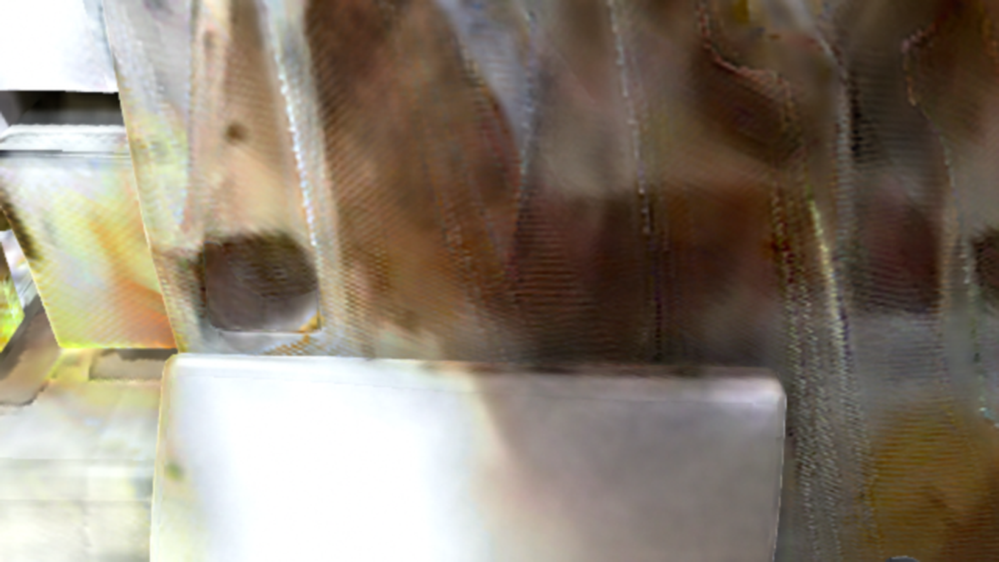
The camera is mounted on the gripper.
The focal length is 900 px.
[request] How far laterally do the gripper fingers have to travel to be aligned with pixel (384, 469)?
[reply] 1.3 cm to the left
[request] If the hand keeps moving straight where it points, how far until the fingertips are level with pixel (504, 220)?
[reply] 1.6 cm
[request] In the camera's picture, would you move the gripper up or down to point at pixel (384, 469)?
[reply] up
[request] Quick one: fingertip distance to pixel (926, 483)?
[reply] 6.9 cm
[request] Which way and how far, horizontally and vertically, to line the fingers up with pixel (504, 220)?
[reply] 0.2 cm to the right, 4.3 cm up
